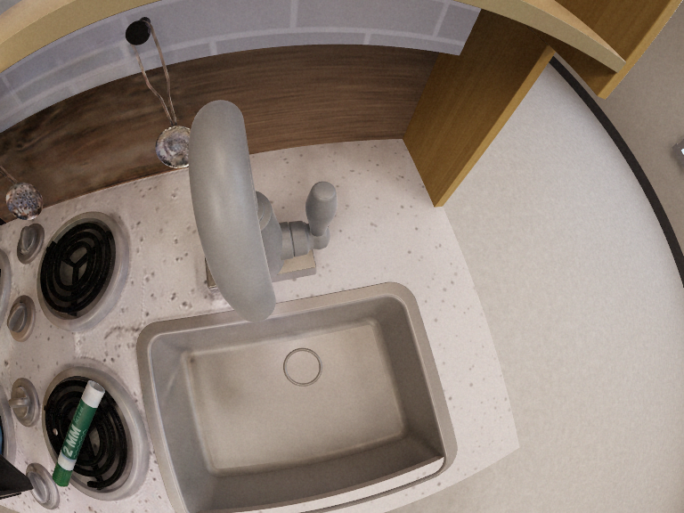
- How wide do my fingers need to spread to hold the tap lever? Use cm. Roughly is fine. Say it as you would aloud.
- Two centimetres
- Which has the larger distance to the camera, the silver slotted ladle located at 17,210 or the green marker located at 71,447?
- The silver slotted ladle
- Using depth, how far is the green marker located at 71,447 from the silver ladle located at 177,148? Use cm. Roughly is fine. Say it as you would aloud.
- Twenty-eight centimetres
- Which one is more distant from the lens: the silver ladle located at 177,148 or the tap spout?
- The silver ladle
